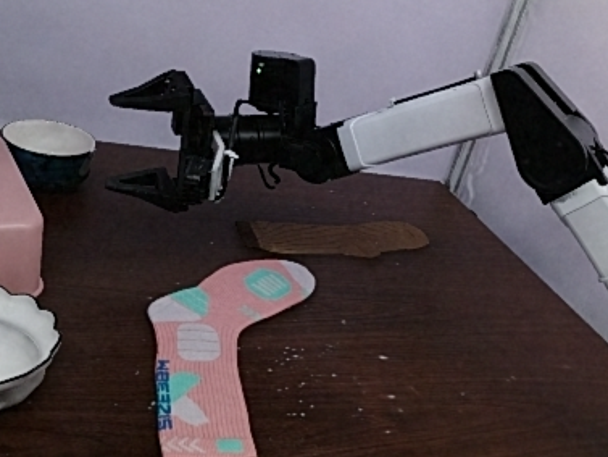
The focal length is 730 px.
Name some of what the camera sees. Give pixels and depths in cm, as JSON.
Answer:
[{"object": "pink sock", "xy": [194, 401], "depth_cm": 68.2}, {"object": "brown sock", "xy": [304, 241], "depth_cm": 101.3}]

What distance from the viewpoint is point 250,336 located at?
0.798 metres

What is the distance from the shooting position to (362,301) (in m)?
0.922

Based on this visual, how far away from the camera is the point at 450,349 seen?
0.876 m

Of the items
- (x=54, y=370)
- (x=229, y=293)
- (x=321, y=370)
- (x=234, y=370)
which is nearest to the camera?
(x=54, y=370)

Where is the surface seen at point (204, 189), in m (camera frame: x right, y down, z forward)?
(-0.096, -0.038, 0.710)

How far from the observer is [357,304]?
912 mm

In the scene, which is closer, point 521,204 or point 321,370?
point 321,370

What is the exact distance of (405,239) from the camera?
110.5 centimetres

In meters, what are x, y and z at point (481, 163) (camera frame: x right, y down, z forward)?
(0.344, -0.124, 1.387)

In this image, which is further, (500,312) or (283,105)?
(500,312)

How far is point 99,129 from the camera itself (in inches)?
46.14

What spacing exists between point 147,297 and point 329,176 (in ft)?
0.779

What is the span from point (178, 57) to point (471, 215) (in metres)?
0.568

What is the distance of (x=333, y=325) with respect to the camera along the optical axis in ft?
2.813

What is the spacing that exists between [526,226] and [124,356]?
786 millimetres

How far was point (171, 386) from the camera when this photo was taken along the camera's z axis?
0.691m

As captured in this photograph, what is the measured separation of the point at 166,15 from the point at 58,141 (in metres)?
0.261
